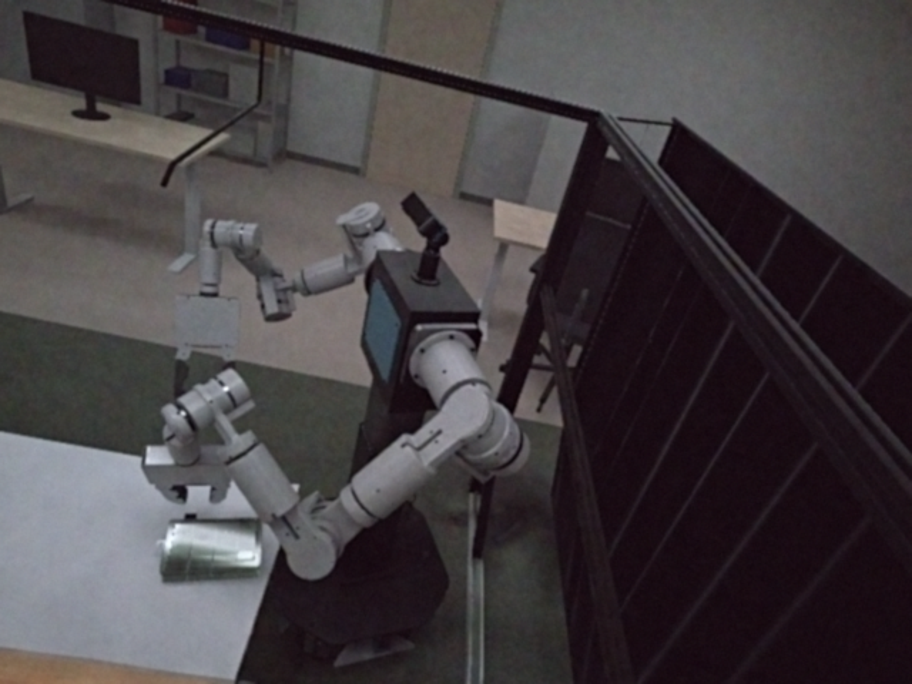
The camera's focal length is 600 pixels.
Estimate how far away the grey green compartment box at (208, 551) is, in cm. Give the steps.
Real span ≈ 13.6 cm
Opposite edges: (208, 518), (208, 581)
Span in the image = 581 - 518 = 63 px
Distance from the camera = focal length × real span / span in the image = 600 × 13.6 / 63 = 129.5 cm
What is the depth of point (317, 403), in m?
2.89
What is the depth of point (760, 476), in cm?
107.7
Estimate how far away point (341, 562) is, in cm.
185.8
